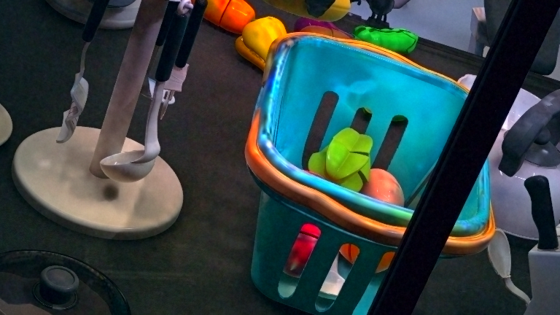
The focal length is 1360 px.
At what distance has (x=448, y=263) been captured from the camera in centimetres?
117.5

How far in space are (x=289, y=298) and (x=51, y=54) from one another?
1.195ft

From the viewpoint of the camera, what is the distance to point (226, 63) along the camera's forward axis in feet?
4.411

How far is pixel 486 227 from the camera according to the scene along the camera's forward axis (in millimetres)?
1001

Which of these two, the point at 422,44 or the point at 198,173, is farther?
the point at 422,44

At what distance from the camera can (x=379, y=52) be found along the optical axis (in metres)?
1.182

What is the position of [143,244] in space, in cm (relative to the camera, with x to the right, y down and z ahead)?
(-10.6, 6.7, 105.4)

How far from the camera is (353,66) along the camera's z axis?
3.817 ft

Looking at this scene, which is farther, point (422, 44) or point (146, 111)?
point (422, 44)

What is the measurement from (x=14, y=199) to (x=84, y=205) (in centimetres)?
5.4

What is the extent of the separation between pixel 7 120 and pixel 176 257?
189 millimetres

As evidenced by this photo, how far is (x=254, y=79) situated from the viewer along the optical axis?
4.388ft

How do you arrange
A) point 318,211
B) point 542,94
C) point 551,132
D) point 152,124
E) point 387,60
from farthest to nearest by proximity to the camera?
point 542,94
point 551,132
point 387,60
point 152,124
point 318,211

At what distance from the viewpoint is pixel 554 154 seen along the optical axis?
4.072 feet

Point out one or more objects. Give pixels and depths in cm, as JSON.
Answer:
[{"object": "toy spoon", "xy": [498, 258], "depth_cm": 105.7}, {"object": "toy ladle", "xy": [138, 168], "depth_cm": 103.6}, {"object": "green toy food", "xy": [364, 147], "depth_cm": 114.8}, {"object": "toy slotted turner", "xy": [66, 132], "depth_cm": 105.6}]

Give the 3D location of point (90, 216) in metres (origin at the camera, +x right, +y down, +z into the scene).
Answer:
(-0.145, 0.045, 1.041)

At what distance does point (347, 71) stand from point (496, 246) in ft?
0.692

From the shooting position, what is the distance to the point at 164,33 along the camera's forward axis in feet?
3.431
